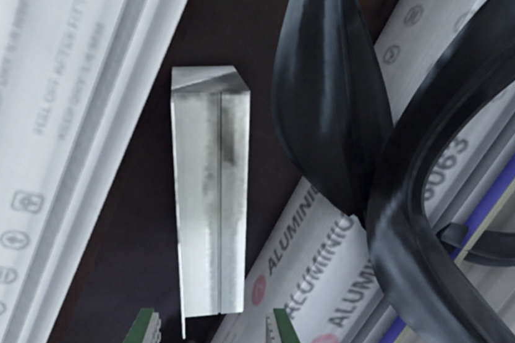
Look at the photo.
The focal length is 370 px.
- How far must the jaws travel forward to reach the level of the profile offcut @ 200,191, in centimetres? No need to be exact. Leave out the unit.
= 2
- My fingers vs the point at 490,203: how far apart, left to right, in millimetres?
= 123 to the right
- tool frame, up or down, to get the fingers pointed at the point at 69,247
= up
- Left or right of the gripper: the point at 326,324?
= right
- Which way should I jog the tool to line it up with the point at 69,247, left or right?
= left
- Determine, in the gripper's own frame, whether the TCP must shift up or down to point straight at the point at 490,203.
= up
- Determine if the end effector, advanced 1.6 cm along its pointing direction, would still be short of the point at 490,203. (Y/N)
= Y
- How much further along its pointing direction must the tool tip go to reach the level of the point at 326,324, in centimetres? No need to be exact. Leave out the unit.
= 5
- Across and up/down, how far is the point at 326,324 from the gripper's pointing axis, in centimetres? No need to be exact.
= 6 to the right, 2 down
